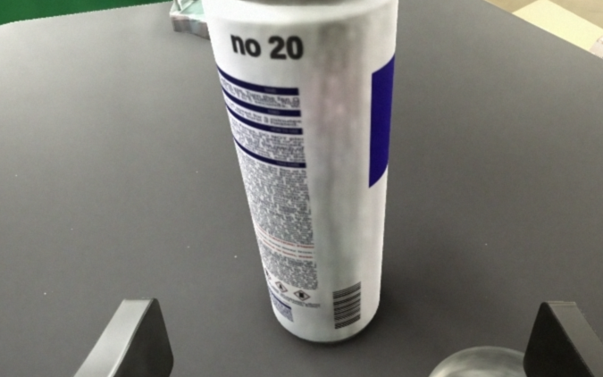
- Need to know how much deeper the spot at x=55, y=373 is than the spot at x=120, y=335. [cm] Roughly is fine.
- Approximately 13cm.
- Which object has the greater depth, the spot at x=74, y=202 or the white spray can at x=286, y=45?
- It's the spot at x=74, y=202.
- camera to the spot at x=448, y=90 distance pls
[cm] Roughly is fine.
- Around 42cm.
